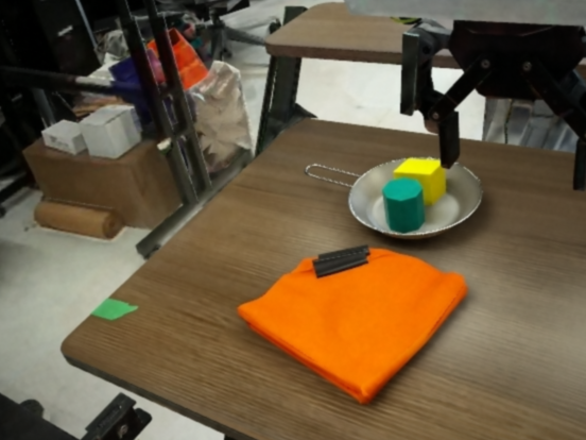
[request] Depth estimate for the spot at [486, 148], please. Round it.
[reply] 29 in.
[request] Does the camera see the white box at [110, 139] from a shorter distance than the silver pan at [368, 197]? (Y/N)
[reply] N.
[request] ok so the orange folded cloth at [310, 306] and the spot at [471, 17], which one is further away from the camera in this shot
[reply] The orange folded cloth at [310, 306].
